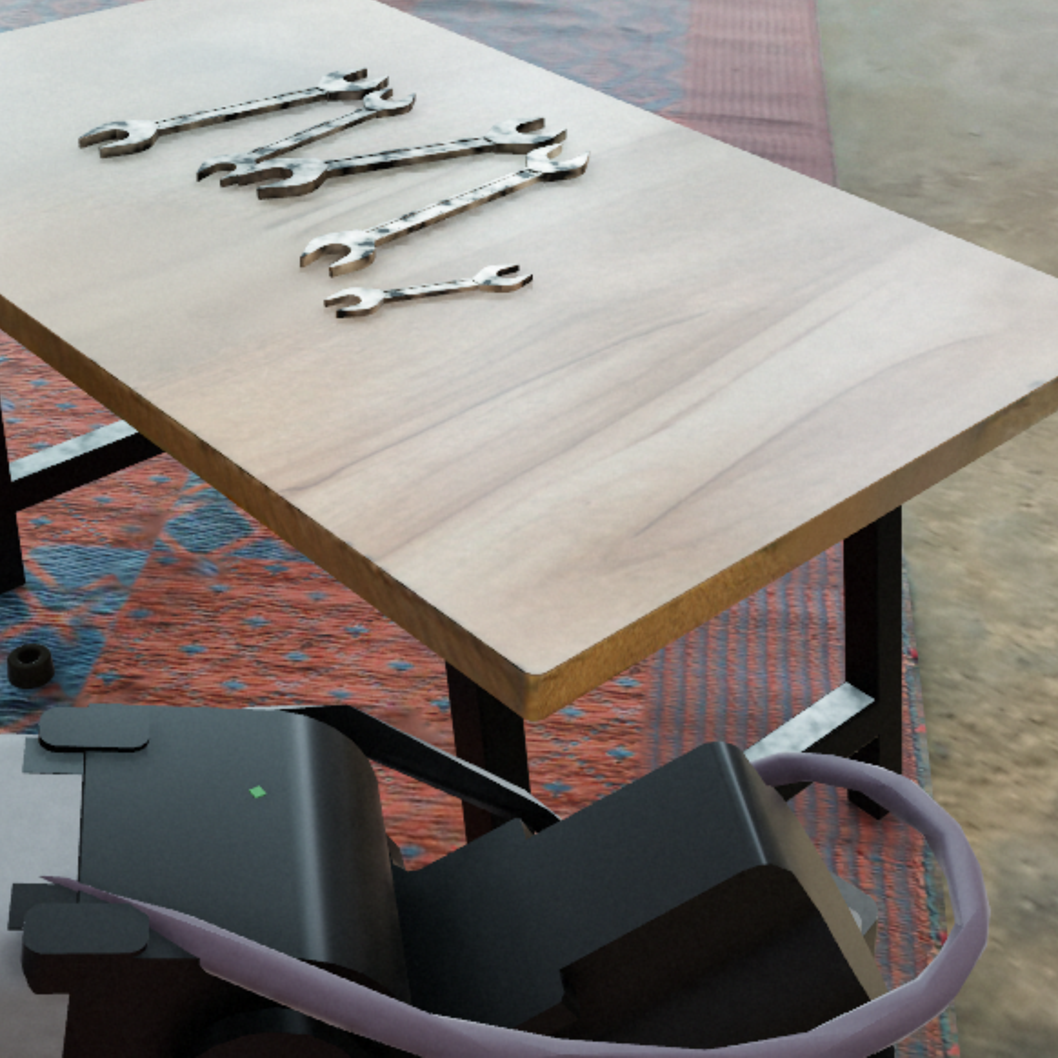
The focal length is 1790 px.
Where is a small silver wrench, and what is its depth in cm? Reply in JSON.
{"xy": [357, 295], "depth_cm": 77.3}
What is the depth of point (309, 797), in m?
0.349
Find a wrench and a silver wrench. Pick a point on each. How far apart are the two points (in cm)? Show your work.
Wrench: at (208, 166), depth ≈ 88.5 cm
Silver wrench: at (339, 82), depth ≈ 98.8 cm
Gap across the image ≈ 7.7 cm
Depth gap = 98.8 − 88.5 = 10.3 cm
Total distance = √(gap across the image² + depth gap²) = √(7.7² + 10.3²) = 12.9 cm
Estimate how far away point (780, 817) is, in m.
0.380
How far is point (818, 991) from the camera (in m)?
0.356
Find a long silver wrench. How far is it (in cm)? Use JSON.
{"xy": [504, 131], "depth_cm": 93.4}
